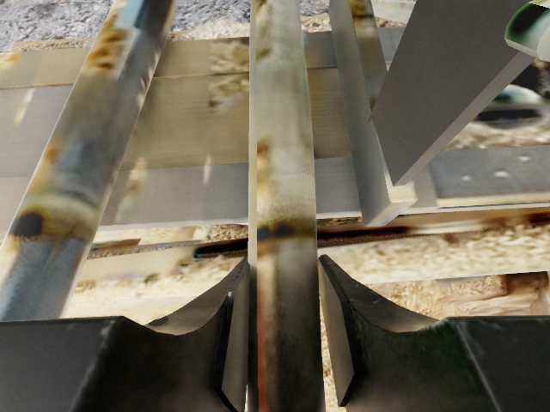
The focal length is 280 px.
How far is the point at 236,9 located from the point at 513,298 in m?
1.564

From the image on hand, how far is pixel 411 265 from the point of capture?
29.3cm

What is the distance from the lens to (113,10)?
0.193 m

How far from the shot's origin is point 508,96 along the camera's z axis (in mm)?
209

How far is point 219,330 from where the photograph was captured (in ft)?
0.272

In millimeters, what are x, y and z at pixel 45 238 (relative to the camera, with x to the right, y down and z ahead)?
(-110, 15, 133)

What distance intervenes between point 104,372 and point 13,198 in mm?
228

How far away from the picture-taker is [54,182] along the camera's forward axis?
142 mm

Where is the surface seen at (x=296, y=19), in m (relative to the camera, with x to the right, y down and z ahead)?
(0.013, -0.114, 0.168)

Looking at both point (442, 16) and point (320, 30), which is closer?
point (442, 16)

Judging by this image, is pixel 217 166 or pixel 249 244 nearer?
pixel 249 244

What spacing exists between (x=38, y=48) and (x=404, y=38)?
1.845 metres

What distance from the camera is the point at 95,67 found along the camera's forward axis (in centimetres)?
17.2

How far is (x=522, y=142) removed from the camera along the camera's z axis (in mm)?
196

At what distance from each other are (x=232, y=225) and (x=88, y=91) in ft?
2.185

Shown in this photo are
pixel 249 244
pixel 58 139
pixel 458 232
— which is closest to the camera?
pixel 249 244

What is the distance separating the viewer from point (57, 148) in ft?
0.492
